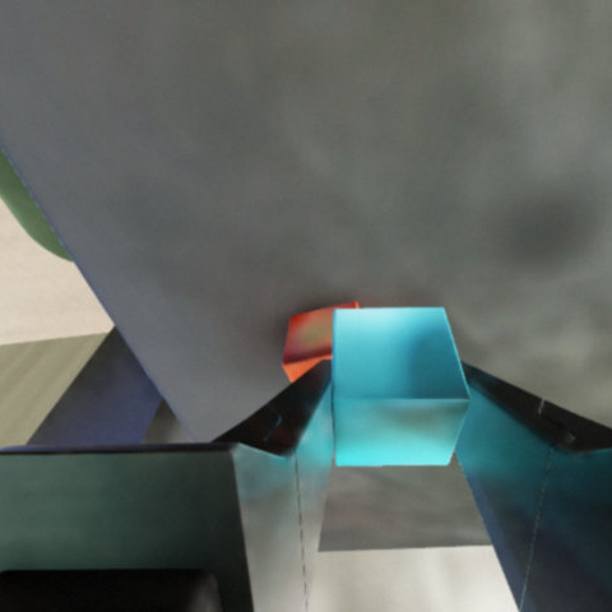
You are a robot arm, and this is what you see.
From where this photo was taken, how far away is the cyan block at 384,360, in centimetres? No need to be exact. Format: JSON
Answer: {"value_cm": 9}
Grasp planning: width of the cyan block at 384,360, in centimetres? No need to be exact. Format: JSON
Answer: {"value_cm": 3}
